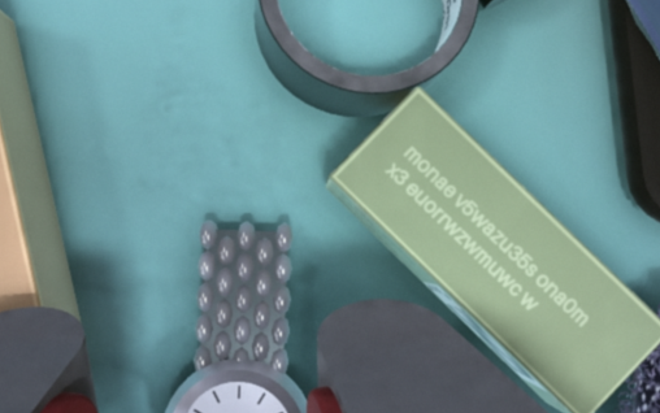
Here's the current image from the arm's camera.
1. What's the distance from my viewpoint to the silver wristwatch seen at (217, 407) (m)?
It's 0.145 meters away.
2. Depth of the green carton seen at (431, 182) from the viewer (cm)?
The green carton seen at (431, 182) sits about 13.6 centimeters away.
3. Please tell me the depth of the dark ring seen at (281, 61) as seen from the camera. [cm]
The depth is 14.6 centimeters.
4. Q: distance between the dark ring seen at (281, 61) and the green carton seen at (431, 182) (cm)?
Straight line: 3.5 centimeters.
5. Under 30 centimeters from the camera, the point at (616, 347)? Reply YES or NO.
YES
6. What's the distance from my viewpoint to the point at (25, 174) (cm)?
I'd estimate 13.9 centimeters.
